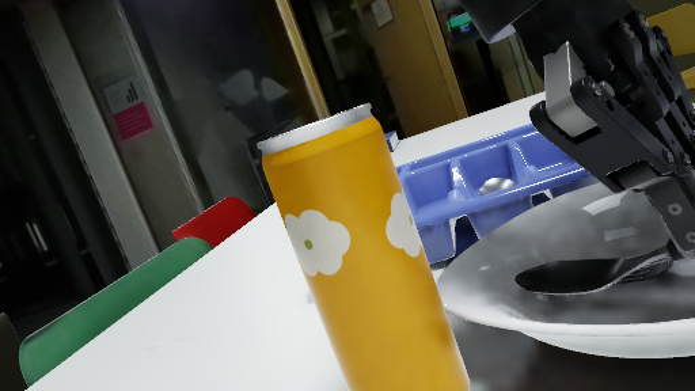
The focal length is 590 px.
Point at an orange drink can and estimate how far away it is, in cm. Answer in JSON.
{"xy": [363, 198], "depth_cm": 24.9}
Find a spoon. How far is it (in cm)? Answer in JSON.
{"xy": [584, 278], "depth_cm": 31.7}
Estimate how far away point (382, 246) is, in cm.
25.3
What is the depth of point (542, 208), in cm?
40.5
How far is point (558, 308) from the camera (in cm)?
32.9
